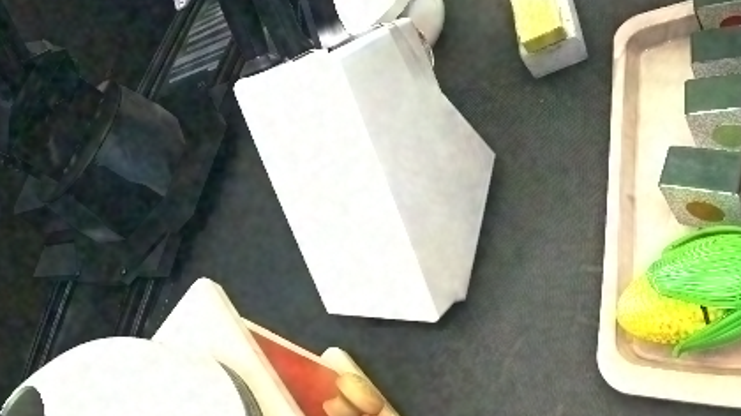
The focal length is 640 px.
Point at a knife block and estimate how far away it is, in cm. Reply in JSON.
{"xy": [396, 240], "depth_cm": 29.3}
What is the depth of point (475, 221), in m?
0.336
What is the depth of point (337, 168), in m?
0.288
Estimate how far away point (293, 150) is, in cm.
29.8
